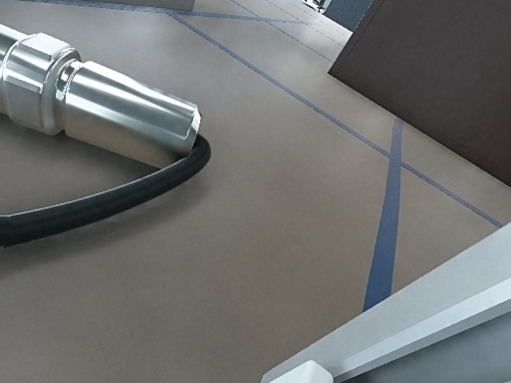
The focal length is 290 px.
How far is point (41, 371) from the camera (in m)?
0.06
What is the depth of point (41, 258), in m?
0.07
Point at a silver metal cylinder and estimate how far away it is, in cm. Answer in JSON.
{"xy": [8, 73], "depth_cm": 8.0}
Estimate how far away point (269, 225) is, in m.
0.11
